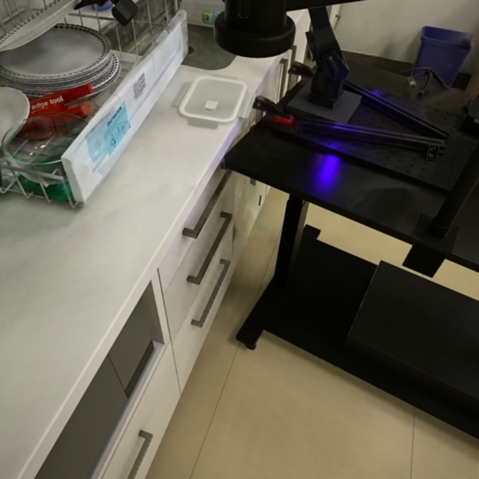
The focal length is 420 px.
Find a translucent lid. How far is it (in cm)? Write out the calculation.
Position in the image: (210, 91)
Opposite edges: (176, 94), (252, 107)
Size in the image = sqrt((252 - 176)^2 + (107 - 94)^2) = 77 px
Physical size: about 18.0 cm
Depth = focal length * physical size / size in the image = 420 * 18.0 / 77 = 98.2 cm
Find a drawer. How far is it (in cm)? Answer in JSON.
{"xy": [194, 341], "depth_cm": 124.8}
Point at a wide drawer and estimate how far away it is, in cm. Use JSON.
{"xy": [146, 440], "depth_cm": 93.8}
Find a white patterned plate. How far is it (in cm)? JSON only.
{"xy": [32, 24], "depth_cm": 97.4}
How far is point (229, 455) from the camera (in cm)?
125.2
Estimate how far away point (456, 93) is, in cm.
112.5
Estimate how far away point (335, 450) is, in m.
1.274
